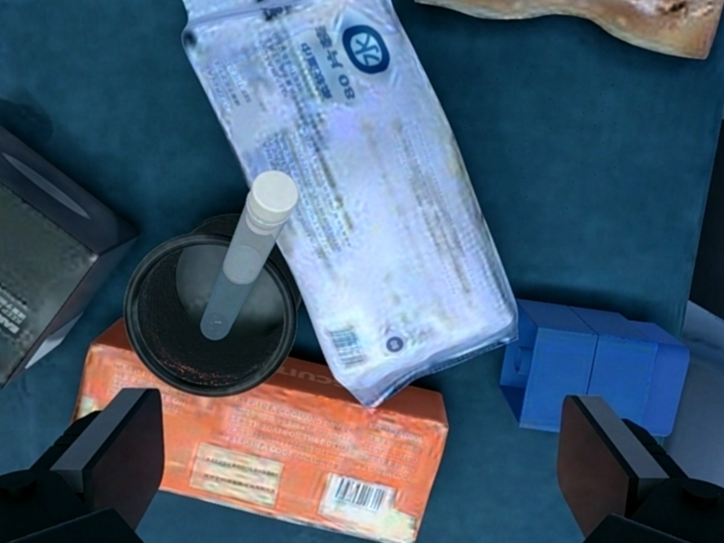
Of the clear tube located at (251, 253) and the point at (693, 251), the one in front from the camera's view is the clear tube located at (251, 253).
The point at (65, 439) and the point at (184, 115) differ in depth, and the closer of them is the point at (65, 439).
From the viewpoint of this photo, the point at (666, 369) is 40.1 cm away.
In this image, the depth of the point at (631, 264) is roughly 45.0 cm.
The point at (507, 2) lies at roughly 40.3 cm from the camera.
